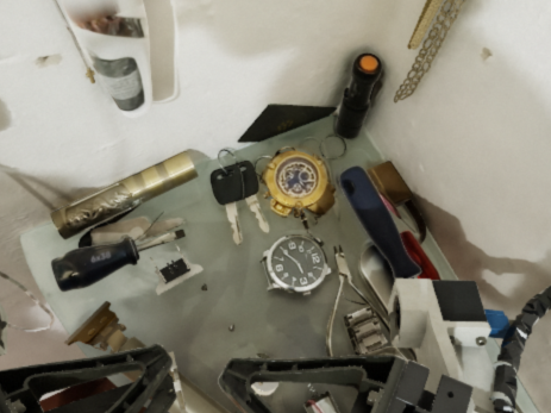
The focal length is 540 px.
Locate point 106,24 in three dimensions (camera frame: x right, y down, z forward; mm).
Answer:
(-70, -76, 228)

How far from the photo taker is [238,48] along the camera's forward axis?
332mm

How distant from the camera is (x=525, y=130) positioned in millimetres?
283

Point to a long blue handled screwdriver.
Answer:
(382,236)

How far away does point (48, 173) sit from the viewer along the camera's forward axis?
0.357 meters

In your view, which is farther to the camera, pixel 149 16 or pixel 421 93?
pixel 421 93

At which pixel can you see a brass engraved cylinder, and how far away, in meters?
[154,185], 0.401 meters

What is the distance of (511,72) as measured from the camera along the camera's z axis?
0.907ft

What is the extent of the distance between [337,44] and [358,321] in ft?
0.642

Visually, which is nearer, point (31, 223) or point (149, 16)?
point (149, 16)

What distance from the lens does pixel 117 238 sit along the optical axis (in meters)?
0.404

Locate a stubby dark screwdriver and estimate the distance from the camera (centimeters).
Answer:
[70, 267], 36.8 centimeters

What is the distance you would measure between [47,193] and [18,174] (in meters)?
0.038

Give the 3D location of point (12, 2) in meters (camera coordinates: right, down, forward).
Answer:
(-0.111, -0.086, 0.232)

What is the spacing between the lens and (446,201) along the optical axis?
38.7 cm

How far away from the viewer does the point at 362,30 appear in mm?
377

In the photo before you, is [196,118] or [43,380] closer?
[43,380]

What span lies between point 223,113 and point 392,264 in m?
0.163

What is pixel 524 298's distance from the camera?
344mm

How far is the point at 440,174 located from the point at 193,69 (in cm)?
18.3
